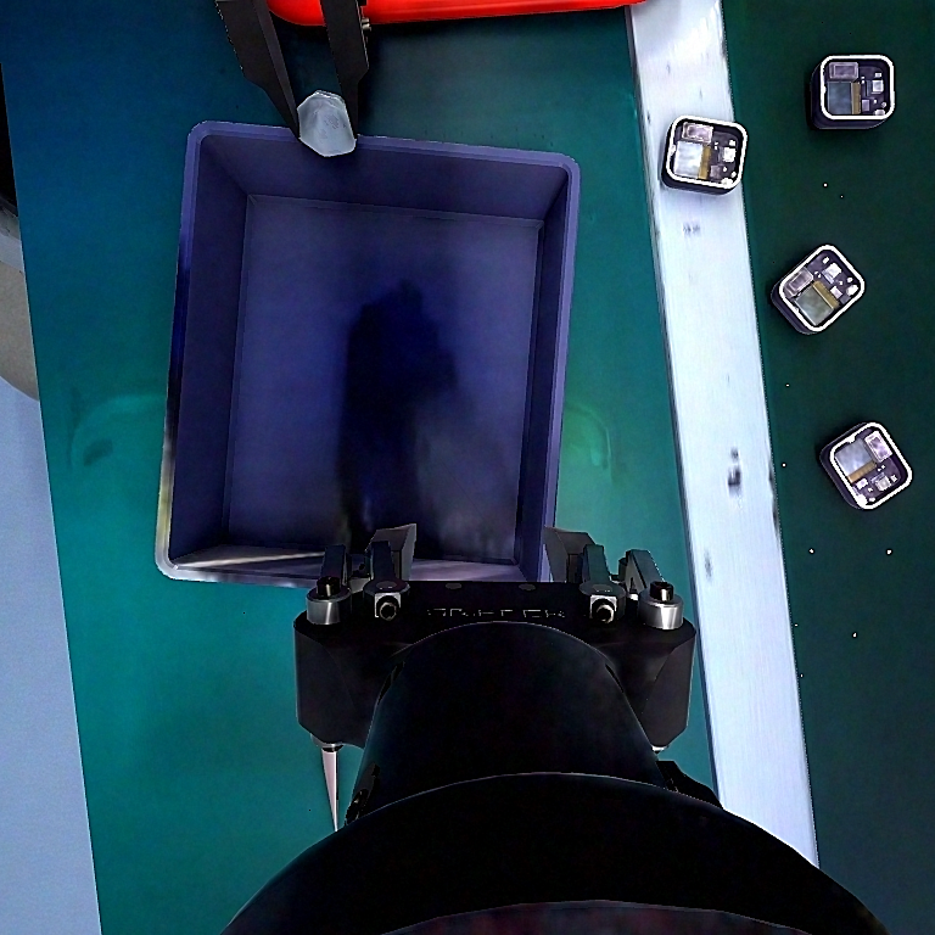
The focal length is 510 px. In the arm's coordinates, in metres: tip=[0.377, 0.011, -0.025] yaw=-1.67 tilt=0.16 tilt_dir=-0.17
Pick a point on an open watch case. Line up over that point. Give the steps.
Open watch case: pixel (850, 85)
Spot straight below the gripper: (472, 515)
Error right in the picture ~ 0.219 m
Error up in the picture ~ 0.257 m
Picture right, in the arm's axes = (cos(yaw), sin(yaw)) = (cos(-1.67), sin(-1.67)) = (-0.099, -0.995)
Picture up, in the arm's axes = (-sin(yaw), cos(yaw)) = (0.995, -0.099)
Move = error right * picture right + error up * picture up = 0.219 * (-0.099, -0.995) + 0.257 * (0.995, -0.099) = (0.234, -0.243) m
New position = tip + move = (0.377, 0.011) + (0.234, -0.243) = (0.611, -0.232) m
Length of the move = sqrt(0.234**2 + (-0.243)**2) = 0.337 m
Lined up to begin with (within 0.02 m)? 0.337 >= 0.02, so no
